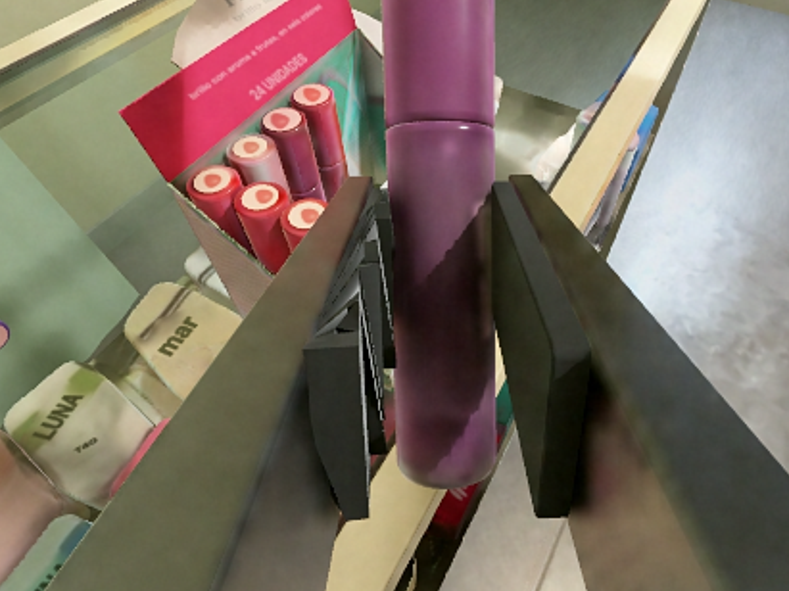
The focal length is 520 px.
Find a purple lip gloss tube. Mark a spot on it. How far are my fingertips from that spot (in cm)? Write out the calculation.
Where the fingertips would meet: pixel (441, 237), depth: about 8.5 cm
Purple lip gloss tube: pixel (425, 386), depth: about 7.8 cm
Ahead = object depth - fingertip depth = 7.8 - 8.5 = -0.7 cm
Right of the fingertips: about -0.2 cm
Down from the fingertips: about 2.3 cm
Distance = sqrt(ahead^2 + right^2 + down^2) = sqrt((-0.7)^2 + (-0.2)^2 + 2.3^2) = 2.4 cm
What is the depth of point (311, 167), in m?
0.21
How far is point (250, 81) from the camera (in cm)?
18.7
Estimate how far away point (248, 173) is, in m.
0.18
